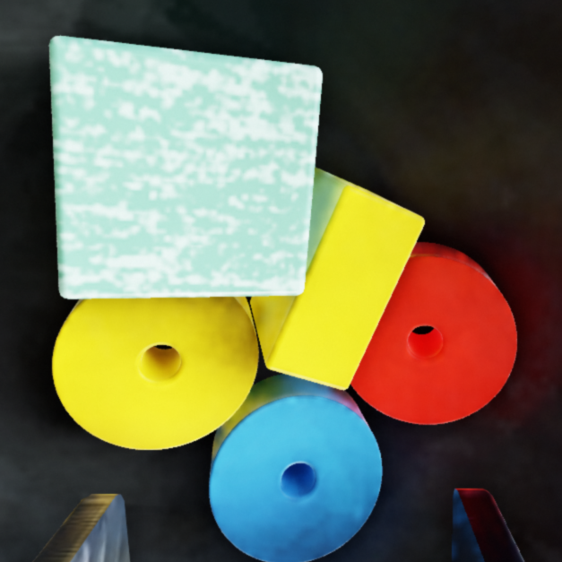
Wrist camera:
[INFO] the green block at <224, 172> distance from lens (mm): 65
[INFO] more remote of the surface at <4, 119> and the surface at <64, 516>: surface at <64, 516>
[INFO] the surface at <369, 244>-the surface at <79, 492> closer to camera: surface at <369, 244>
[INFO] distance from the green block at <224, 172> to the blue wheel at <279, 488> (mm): 68
